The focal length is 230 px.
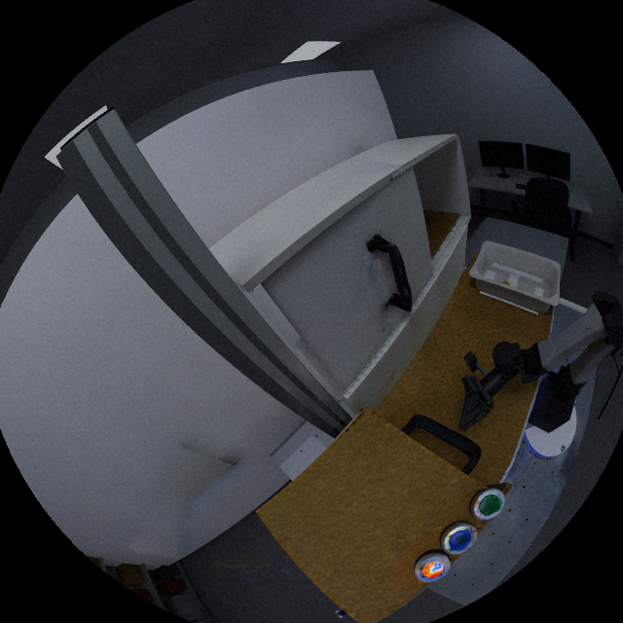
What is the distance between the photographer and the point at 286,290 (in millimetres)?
357

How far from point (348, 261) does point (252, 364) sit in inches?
9.94

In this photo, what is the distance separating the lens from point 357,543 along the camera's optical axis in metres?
0.289

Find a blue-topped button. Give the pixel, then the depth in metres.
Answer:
(448, 531), 0.218 metres

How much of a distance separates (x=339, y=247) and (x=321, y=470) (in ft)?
1.596

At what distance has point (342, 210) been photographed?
1.200 feet

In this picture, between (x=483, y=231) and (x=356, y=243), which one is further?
(x=483, y=231)

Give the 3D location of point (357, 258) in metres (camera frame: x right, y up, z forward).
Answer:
(0.091, 0.104, 0.435)

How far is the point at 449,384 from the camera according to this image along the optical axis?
0.649 meters

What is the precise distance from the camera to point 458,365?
26.56 inches

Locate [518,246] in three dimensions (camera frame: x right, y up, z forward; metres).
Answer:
(1.397, 0.437, 1.058)

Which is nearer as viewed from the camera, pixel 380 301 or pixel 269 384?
pixel 269 384

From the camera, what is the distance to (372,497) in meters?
0.357

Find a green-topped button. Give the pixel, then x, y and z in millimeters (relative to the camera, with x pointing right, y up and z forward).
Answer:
[483, 494], at (314, -334, 237)

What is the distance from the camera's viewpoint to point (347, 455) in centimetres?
45.0

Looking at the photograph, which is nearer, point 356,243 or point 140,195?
point 140,195

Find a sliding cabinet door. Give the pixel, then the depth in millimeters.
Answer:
(371, 295), 499 millimeters

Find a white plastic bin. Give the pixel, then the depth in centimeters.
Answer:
(511, 265), 78.7 centimeters

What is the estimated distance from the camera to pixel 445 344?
2.474 ft

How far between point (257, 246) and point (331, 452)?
47.5 centimetres

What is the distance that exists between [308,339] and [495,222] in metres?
1.857
